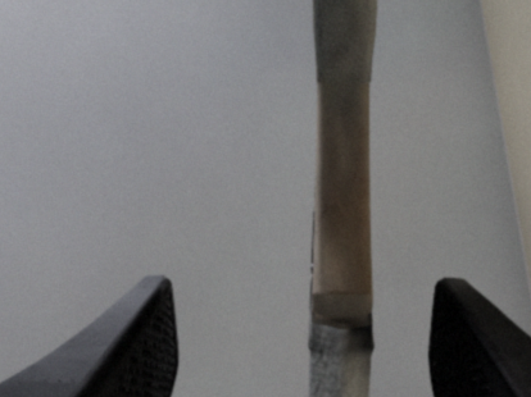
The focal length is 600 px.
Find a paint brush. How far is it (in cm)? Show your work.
Pixel: (337, 220)
Edges: (314, 204), (370, 205)
Span in pixels = √((370 - 314)² + (205 - 204)²) = 56 px
Actual span ≈ 1.1 cm
Distance from the camera = focal length × actual span / span in pixels = 600 × 1.1 / 56 = 11.8 cm
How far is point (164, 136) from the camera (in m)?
0.628
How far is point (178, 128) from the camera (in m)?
0.633
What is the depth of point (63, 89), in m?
0.663
